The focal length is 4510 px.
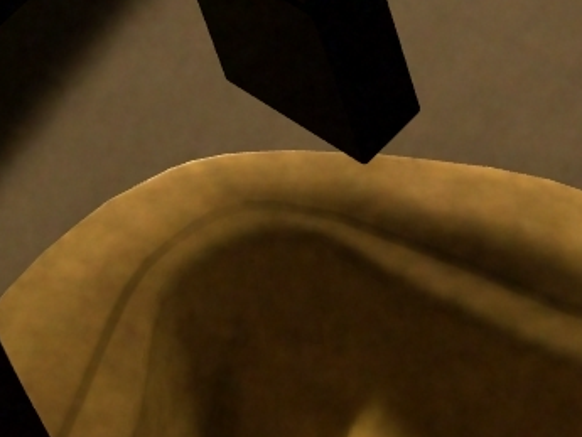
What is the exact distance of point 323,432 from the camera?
0.452 m

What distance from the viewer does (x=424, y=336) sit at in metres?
0.444

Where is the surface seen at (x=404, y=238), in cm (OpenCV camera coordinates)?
(1.1, 0.2, 44.6)

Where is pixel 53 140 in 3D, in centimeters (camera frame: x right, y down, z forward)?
(-2.9, -0.9, 54.7)

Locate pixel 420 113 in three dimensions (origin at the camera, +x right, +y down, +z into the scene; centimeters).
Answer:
(1.6, -1.3, 55.0)

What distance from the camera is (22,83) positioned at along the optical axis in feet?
1.817

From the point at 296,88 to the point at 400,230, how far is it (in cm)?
5.5

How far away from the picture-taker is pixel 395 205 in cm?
44.7

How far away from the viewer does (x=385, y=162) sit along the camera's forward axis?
451 millimetres

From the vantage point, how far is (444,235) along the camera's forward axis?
44.5 cm

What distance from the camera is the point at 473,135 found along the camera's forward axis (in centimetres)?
54.8

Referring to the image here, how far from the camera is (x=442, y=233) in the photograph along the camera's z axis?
44.6 cm

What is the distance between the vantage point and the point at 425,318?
444 mm
